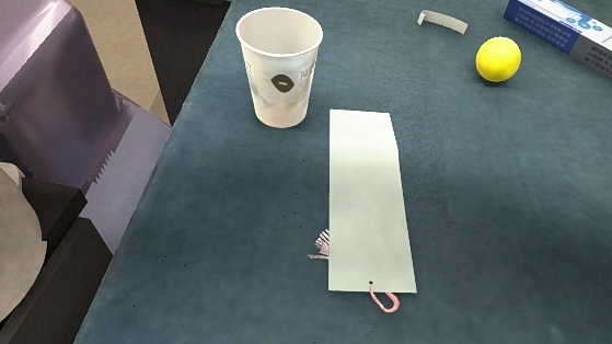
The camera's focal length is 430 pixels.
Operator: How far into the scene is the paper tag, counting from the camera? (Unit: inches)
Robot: 14.9 inches
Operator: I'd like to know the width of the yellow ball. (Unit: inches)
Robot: 1.9 inches
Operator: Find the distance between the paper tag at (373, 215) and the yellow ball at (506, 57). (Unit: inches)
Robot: 10.2 inches
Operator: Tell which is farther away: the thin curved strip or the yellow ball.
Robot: The thin curved strip
